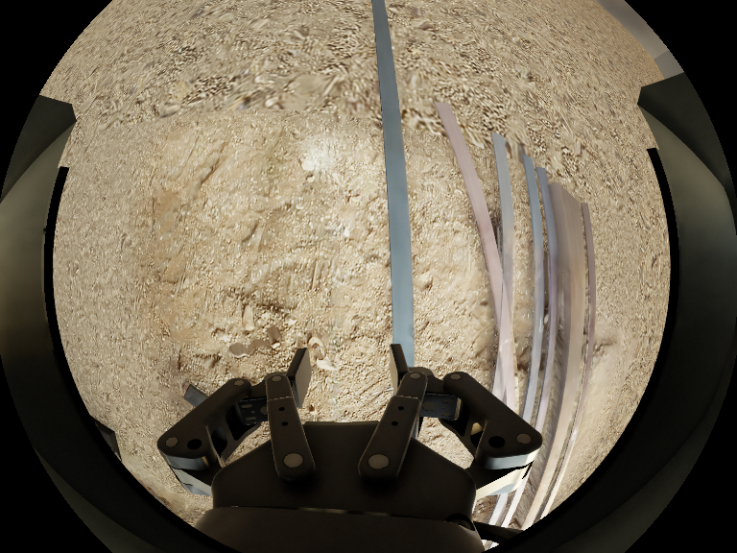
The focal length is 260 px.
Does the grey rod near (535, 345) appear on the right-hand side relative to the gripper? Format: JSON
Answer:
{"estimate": true}
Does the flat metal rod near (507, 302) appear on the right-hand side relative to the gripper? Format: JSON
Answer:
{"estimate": true}
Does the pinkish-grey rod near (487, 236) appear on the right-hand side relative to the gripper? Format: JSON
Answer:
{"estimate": true}
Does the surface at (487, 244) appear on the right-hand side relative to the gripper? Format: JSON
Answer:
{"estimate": true}
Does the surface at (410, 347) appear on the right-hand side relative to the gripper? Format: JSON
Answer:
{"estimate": true}
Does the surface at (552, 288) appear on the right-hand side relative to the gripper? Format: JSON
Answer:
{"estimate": true}
